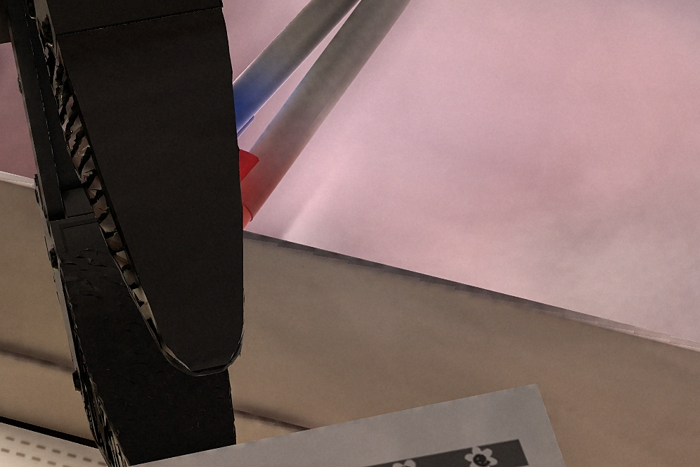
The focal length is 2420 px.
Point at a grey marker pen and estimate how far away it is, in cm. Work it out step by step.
Position in the image: (345, 56)
Edge pixels: (307, 72), (341, 97)
Span in the image = sqrt((341 - 307)^2 + (97 - 72)^2) = 42 px
Real span: about 1.2 cm
Depth = focal length * real span / span in the image = 2420 * 1.2 / 42 = 69.1 cm
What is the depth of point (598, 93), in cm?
68.3
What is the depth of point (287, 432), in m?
0.581
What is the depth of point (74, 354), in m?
0.472
